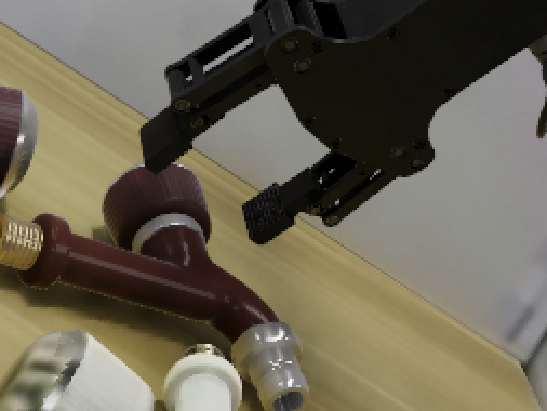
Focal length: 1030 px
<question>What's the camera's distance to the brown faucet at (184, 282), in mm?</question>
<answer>about 358mm</answer>
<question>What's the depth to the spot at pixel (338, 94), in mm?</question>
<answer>about 351mm</answer>
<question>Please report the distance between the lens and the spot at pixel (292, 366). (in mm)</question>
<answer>about 360mm</answer>
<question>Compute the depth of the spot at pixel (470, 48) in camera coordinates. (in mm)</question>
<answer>about 348mm</answer>
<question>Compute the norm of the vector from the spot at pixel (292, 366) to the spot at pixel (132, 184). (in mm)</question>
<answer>about 92mm</answer>
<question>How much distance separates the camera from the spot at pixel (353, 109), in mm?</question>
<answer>about 358mm</answer>
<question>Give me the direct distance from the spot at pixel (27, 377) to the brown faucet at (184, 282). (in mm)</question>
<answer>about 124mm</answer>
